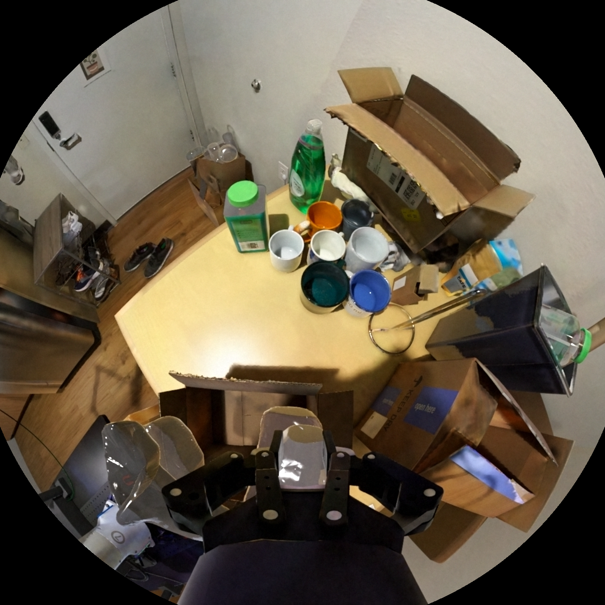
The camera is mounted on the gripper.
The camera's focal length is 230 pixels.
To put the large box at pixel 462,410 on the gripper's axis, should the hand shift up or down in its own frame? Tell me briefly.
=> The gripper should go down.
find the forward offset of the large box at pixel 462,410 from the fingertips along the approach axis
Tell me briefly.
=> Roughly 8.5 centimetres.
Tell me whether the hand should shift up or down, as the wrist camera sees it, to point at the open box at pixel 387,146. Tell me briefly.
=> Move up in the image.
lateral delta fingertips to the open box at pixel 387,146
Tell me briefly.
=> Best guess: 13.4 centimetres right.
